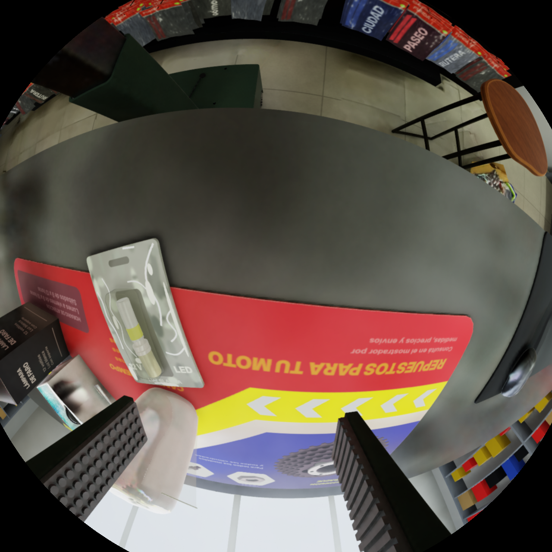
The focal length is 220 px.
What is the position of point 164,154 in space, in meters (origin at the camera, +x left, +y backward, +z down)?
(0.076, -0.117, -0.083)

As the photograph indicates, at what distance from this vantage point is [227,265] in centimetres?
14.0

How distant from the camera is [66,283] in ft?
0.471

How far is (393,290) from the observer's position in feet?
0.472

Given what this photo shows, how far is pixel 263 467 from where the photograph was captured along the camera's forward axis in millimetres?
224

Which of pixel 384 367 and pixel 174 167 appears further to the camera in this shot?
pixel 384 367

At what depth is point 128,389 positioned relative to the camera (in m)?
0.180

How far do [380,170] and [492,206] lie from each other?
0.132m

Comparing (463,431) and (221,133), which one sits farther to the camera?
(463,431)

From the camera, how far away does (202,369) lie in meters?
0.164

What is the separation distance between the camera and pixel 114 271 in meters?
0.136

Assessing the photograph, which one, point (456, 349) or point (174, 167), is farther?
point (456, 349)

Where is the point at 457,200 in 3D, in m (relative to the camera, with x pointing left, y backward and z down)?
(-0.145, -0.121, -0.060)

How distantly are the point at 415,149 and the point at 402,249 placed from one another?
0.247ft

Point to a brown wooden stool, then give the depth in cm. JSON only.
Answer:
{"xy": [475, 149], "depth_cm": 43.6}

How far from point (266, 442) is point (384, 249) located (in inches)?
9.38

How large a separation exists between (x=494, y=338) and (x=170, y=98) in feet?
2.777

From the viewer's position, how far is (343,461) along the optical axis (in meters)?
0.049
